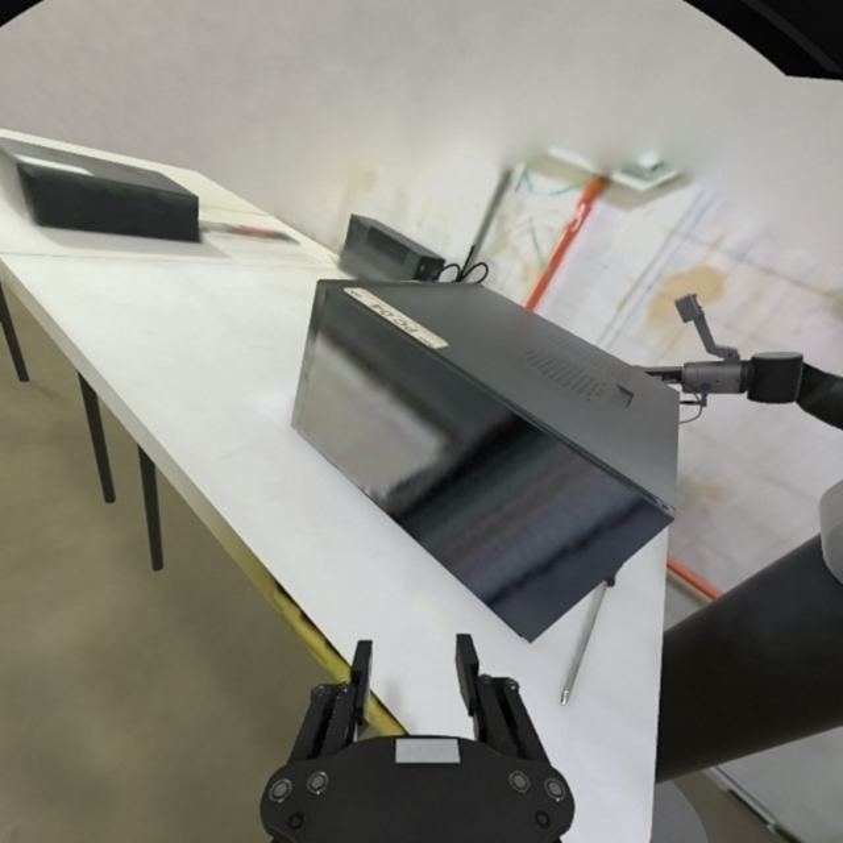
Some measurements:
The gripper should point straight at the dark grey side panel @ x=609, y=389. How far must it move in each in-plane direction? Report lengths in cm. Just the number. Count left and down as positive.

-21.0, -12.8

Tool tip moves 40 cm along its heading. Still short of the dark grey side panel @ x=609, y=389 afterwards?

nope

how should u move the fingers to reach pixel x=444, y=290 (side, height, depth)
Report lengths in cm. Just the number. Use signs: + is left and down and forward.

-4.6, -25.6, 31.6

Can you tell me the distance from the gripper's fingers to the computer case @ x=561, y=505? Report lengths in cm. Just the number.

14.2

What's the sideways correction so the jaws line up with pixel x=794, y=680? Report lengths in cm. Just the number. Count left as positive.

-36.0

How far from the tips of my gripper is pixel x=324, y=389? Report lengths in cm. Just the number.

26.0

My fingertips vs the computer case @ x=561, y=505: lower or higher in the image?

lower

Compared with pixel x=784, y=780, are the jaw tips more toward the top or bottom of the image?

top

